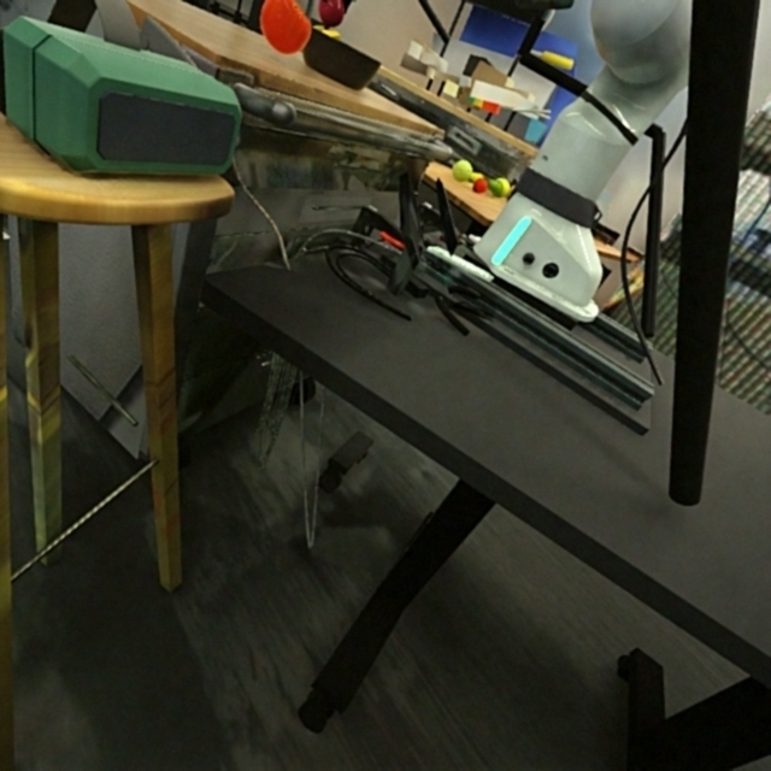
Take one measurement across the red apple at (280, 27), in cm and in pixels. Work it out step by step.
Actual size: about 7.9 cm
Endpoints: (261, 27), (310, 27)
Size in the image = 310 - 261 = 49 px
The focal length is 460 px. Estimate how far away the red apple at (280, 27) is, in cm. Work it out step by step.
Distance from the camera = focal length * actual size / size in the image = 460 * 7.9 / 49 = 74.2 cm
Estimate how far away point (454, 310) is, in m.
0.65
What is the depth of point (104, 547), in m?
0.91
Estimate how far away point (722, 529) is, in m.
0.48
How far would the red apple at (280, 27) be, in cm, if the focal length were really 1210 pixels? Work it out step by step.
Distance from the camera = focal length * actual size / size in the image = 1210 * 7.9 / 49 = 195.1 cm
